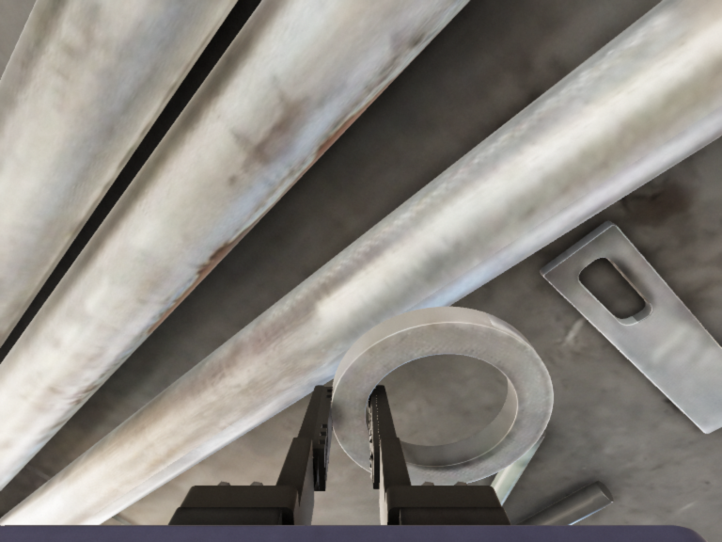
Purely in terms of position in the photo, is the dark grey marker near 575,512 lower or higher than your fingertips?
Lower.

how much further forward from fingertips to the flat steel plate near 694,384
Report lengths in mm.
65 mm.

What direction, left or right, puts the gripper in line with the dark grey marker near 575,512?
Right.

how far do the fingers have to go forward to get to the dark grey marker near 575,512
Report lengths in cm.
8.6 cm.

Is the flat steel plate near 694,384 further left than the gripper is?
No.

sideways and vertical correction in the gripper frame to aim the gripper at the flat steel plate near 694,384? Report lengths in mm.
Right: 206 mm, down: 30 mm.

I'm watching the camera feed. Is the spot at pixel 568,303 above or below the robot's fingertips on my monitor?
Above.

